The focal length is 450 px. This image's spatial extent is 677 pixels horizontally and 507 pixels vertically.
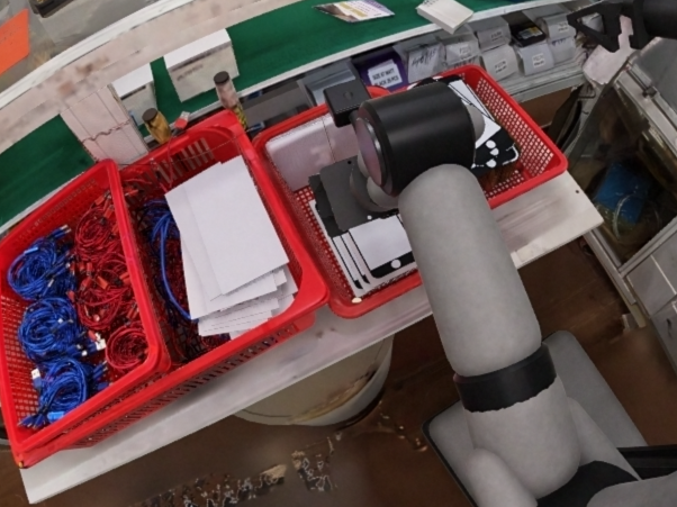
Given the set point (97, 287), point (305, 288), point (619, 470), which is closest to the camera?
point (619, 470)

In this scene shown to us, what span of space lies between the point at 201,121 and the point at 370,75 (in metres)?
0.27

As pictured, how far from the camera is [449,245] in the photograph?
249 mm

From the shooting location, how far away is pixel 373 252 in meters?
0.60

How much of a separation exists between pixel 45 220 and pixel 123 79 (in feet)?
0.71

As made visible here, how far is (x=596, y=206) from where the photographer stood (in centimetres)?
123.0

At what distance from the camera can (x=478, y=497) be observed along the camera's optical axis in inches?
9.30

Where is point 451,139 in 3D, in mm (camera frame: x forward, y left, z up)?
(253, -64, 67)

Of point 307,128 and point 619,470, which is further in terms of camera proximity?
point 307,128

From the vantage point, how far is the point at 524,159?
63.1cm

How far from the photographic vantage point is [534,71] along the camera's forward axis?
0.82m

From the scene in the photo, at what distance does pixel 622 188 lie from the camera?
1226mm

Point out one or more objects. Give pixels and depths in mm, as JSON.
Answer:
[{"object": "orange card", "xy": [3, 54], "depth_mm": 440}, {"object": "red cable basket", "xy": [156, 360], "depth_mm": 400}]

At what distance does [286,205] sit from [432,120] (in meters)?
0.33

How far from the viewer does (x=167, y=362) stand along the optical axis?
46.2cm

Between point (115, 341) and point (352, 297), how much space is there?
0.30m

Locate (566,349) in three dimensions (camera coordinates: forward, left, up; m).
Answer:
(1.060, -0.591, -0.245)

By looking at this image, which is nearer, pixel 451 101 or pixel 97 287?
pixel 451 101
